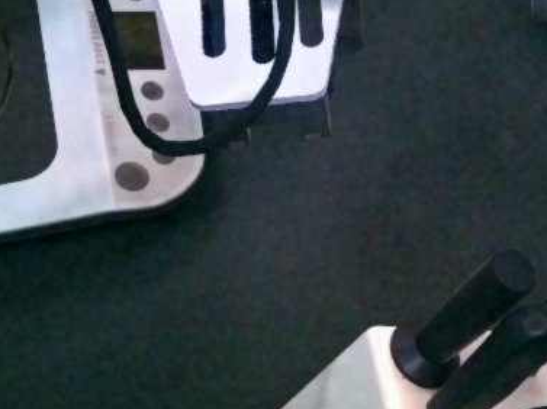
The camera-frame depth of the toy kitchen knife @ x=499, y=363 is sixty centimetres.
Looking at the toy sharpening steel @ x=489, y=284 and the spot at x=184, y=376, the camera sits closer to the toy sharpening steel @ x=489, y=284.
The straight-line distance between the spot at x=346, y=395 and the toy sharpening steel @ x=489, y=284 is seven centimetres.
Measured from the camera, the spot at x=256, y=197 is eighty-one centimetres away.
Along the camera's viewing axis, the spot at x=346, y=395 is sixty-four centimetres out.
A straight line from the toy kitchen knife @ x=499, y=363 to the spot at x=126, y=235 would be twenty-five centimetres long.
